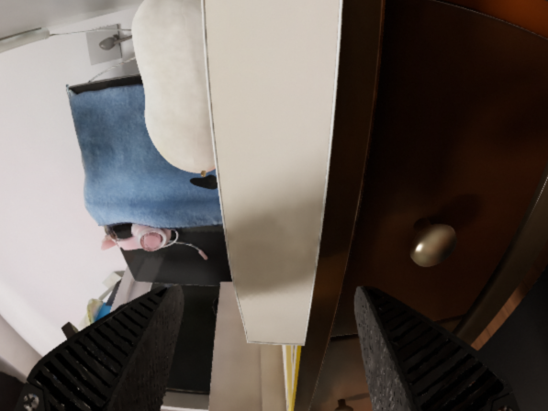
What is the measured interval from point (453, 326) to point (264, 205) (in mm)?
269

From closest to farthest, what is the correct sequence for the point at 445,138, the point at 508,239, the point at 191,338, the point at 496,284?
1. the point at 445,138
2. the point at 508,239
3. the point at 496,284
4. the point at 191,338

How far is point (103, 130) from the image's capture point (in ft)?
1.76

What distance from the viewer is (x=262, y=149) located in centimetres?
6.3

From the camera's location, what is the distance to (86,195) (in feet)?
1.98

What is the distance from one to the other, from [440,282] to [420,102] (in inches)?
5.48

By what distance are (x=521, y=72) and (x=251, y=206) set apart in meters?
0.15

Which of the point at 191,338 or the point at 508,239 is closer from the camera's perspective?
the point at 508,239

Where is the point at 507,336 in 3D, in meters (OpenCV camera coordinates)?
(0.399, 0.228, 0.371)

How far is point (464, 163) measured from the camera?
134 mm

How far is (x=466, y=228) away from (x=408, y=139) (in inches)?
3.26

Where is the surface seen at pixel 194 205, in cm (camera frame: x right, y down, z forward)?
(-17.0, 0.1, 62.2)

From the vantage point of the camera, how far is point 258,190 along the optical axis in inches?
2.72

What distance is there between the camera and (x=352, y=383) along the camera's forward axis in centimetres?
29.8

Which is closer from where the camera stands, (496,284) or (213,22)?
(213,22)

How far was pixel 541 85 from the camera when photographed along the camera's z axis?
0.11 m

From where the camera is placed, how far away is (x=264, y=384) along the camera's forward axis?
1.198 ft
